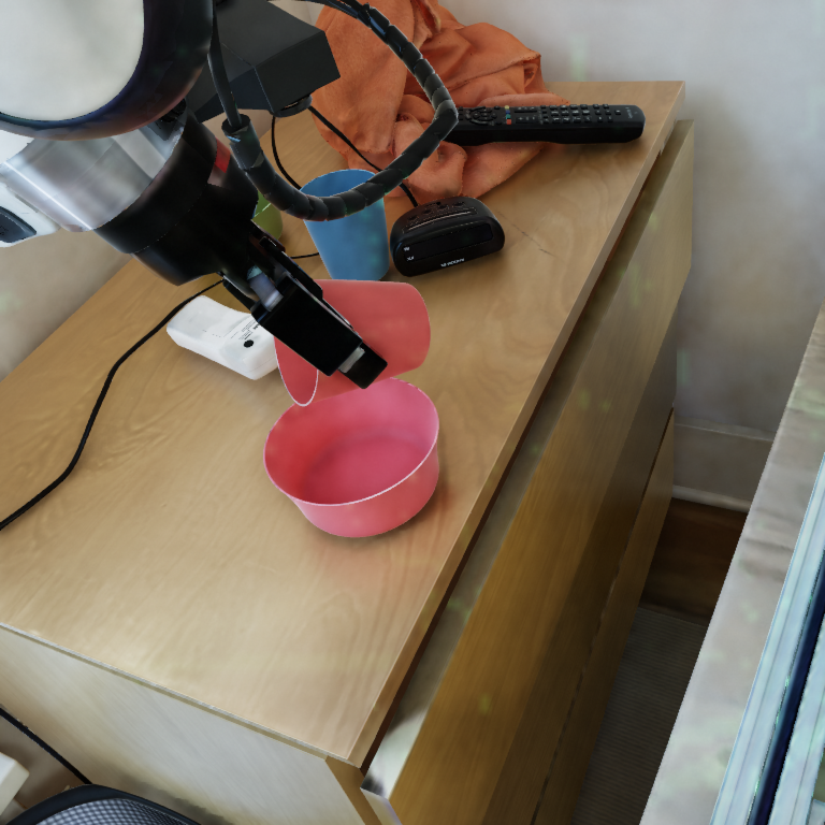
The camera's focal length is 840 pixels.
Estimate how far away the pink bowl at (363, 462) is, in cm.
57.5
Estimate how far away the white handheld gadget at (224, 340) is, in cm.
73.3
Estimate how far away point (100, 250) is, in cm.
88.4
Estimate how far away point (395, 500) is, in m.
0.528
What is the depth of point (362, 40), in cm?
84.7
